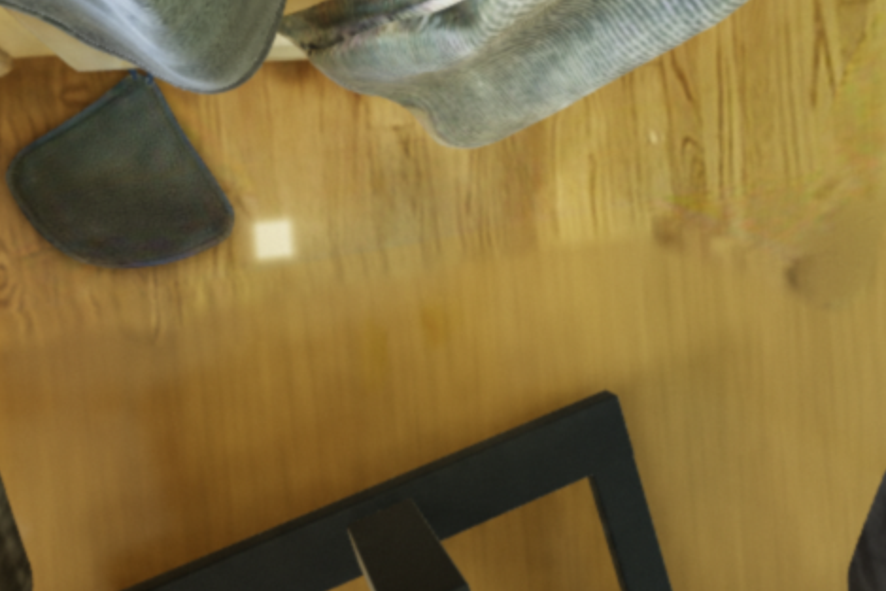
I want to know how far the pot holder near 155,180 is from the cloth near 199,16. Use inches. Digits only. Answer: 26.5
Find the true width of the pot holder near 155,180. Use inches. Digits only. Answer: 7.3
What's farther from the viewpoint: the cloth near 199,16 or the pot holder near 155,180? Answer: pot holder
